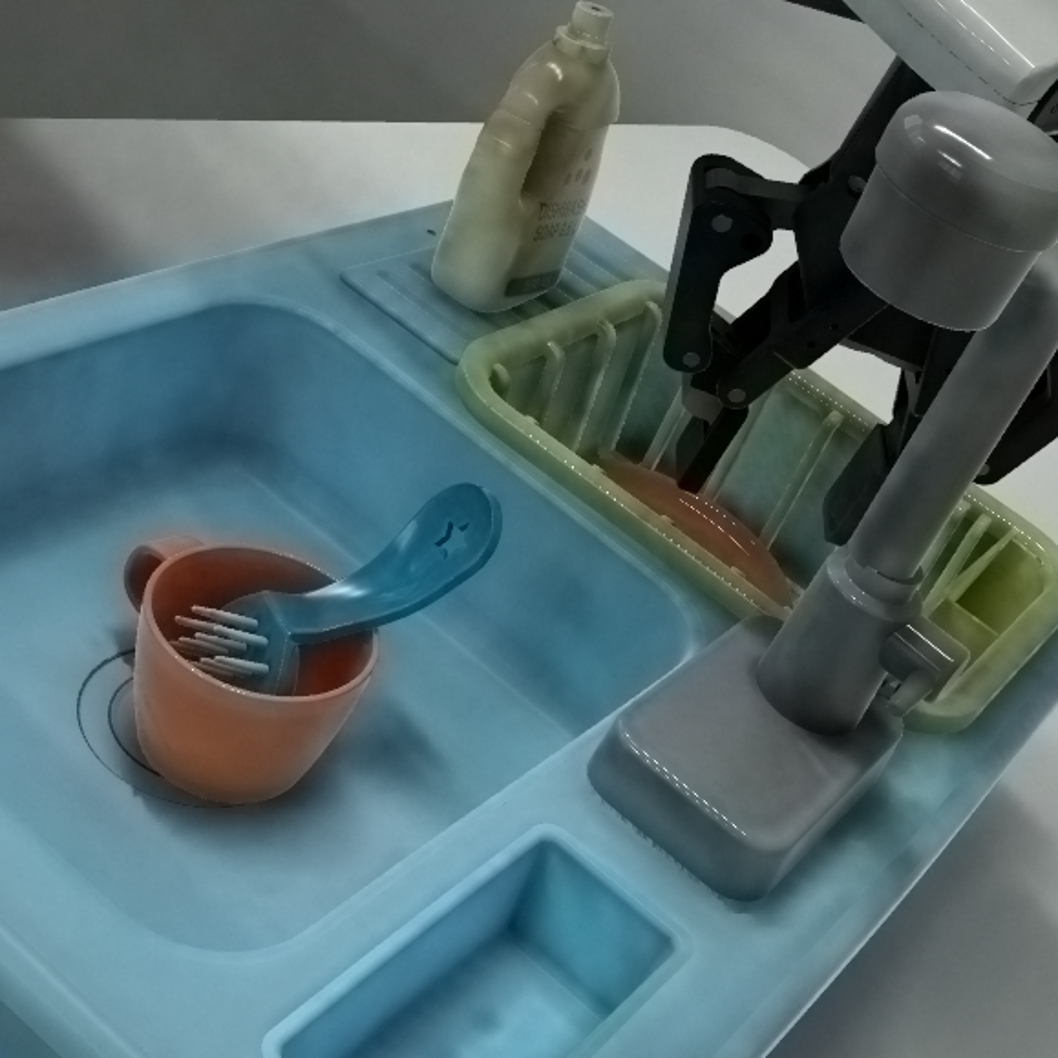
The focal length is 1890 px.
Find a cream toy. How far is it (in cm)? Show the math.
Position in the image: (561, 97)
Edge pixels: (483, 312), (589, 1)
Size in pixels = sqrt((589 - 483)^2 + (312 - 1)^2) = 329 px
True size: about 10.0 cm
Distance from the camera = focal length * true size / size in pixels = 1890 * 10.0 / 329 = 57.4 cm
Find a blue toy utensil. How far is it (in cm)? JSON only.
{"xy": [421, 572], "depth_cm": 47.9}
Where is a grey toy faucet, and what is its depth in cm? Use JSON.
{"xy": [1004, 271], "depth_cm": 29.4}
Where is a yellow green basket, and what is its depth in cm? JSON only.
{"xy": [730, 594], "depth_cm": 51.3}
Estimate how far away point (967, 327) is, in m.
0.300
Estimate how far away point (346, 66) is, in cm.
142.2
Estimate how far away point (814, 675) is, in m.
0.449
